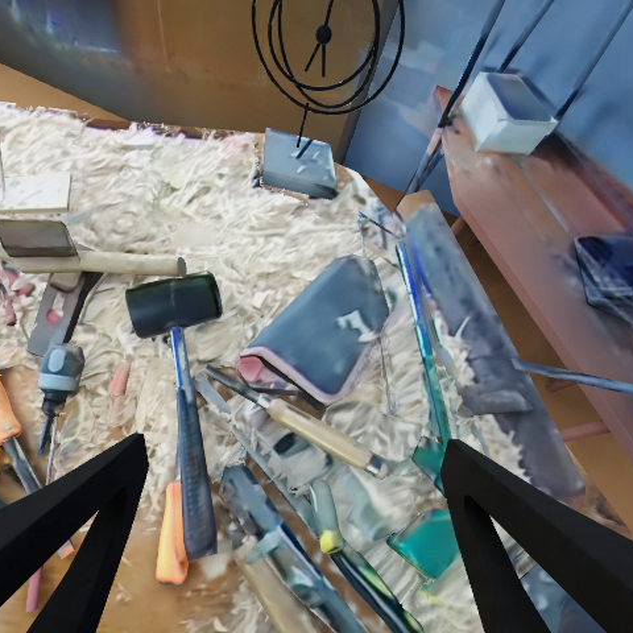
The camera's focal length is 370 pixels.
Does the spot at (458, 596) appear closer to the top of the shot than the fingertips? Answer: No
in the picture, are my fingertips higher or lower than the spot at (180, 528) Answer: Higher
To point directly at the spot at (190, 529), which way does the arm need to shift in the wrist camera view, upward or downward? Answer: Down
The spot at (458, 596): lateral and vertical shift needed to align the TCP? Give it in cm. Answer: Right 14.9 cm / down 28.8 cm
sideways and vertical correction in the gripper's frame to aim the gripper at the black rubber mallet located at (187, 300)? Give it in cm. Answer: Left 11.6 cm / down 6.5 cm
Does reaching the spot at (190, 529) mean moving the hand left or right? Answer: Left
